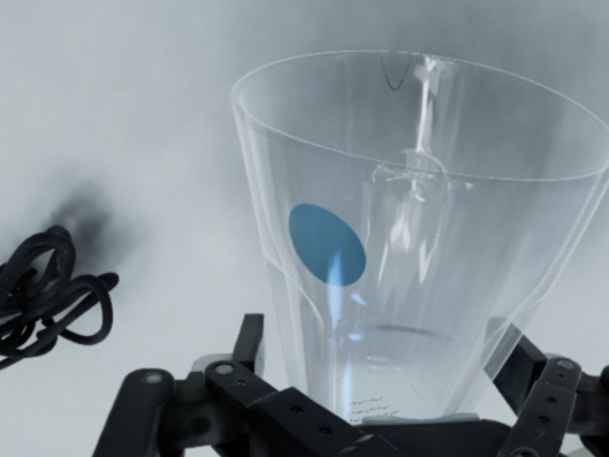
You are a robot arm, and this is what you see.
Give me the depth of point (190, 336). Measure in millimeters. Approximately 203 mm.
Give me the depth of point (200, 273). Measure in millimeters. Approximately 184 mm.
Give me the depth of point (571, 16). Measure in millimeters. Approximately 127 mm.
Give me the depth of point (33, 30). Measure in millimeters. Approximately 131 mm.
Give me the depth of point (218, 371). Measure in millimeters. Approximately 108 mm.
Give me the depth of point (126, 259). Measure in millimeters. Approximately 181 mm.
